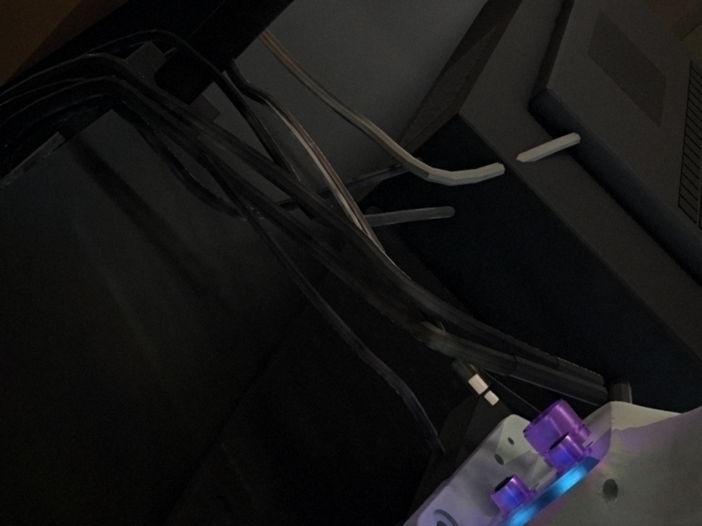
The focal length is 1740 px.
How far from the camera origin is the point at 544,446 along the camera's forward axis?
72.6 centimetres

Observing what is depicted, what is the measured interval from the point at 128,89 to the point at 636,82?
1.607ft

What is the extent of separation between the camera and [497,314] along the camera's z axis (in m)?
0.994

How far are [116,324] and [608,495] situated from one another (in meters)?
0.226

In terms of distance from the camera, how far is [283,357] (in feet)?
2.628

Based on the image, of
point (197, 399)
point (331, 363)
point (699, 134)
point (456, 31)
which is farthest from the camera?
point (456, 31)

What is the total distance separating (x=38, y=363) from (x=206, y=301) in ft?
0.446

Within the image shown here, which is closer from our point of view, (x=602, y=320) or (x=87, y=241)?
(x=87, y=241)

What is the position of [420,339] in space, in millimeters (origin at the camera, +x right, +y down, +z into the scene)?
(29, 32, 724)

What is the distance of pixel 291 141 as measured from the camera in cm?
98.5

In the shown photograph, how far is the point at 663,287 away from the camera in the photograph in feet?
3.320

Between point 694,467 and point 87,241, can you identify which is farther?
point 87,241

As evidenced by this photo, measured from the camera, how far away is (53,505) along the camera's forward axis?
63.7cm

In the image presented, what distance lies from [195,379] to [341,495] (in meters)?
0.082

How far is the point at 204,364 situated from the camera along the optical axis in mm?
770

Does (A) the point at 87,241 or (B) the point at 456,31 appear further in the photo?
(B) the point at 456,31

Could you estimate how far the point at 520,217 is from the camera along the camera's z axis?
968 mm

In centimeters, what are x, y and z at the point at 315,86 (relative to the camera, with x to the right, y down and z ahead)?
(-2.0, -9.8, 95.9)

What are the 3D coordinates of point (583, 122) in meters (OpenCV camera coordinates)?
(0.139, -0.084, 1.040)

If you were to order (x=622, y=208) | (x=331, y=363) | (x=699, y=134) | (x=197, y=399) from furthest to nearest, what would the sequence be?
(x=699, y=134) > (x=622, y=208) > (x=331, y=363) > (x=197, y=399)

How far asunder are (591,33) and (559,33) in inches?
1.69

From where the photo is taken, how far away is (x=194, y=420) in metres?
0.737

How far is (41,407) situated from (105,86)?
0.189 meters
